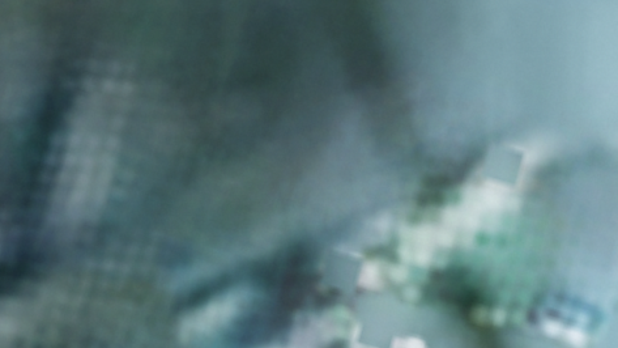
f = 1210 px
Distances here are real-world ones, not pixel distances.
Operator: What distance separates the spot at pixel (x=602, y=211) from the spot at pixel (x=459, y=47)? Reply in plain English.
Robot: Estimated: 3.0 cm.
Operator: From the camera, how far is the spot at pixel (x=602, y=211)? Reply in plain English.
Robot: Depth: 16.8 cm.
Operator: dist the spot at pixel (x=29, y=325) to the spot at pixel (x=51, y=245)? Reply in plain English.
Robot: Straight line: 1.1 cm.
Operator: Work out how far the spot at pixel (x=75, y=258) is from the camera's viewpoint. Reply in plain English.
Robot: Maybe 16.3 cm.
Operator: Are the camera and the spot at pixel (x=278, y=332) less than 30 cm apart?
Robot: Yep
